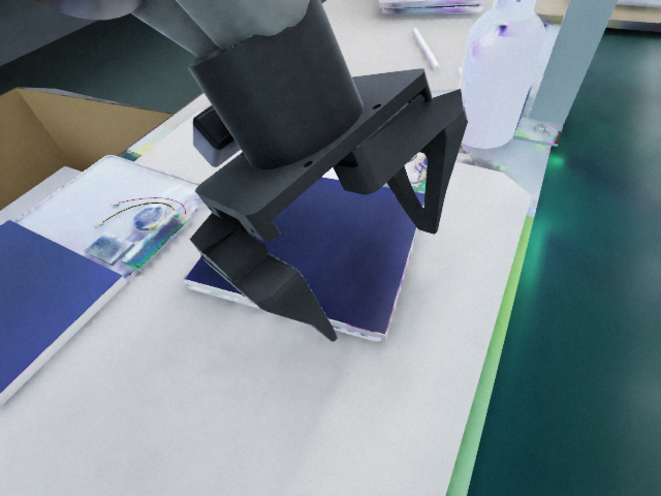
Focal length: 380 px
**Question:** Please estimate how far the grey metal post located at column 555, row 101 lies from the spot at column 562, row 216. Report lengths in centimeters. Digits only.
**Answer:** 12.9

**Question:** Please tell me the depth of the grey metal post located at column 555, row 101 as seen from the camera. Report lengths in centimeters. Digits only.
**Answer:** 36.7

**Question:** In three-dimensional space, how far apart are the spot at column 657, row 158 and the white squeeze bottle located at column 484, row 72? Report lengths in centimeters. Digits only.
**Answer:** 18.5

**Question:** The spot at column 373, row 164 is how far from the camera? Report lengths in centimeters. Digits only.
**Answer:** 15.7

